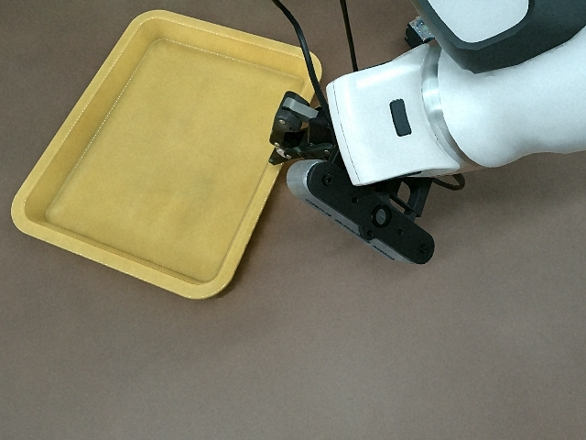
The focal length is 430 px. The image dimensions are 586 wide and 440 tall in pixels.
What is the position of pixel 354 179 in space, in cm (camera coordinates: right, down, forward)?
(3.6, -2.4, 25.4)

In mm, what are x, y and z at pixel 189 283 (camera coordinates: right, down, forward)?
(-105, 64, 436)

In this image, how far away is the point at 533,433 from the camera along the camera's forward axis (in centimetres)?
40.4

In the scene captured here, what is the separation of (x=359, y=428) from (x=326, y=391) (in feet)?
0.15

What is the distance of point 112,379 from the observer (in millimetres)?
437

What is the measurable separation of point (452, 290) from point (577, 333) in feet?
0.41

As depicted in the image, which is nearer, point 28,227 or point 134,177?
point 28,227

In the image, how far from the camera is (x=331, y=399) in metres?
0.42

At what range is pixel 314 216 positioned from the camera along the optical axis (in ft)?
1.61

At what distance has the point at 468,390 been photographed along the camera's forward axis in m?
0.42

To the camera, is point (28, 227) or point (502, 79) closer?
point (502, 79)

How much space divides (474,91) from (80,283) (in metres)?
0.43

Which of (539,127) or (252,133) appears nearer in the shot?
(539,127)

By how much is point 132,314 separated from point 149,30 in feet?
1.22

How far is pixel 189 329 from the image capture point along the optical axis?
45.2cm

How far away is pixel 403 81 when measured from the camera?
0.25 metres

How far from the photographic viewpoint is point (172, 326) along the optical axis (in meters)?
0.45
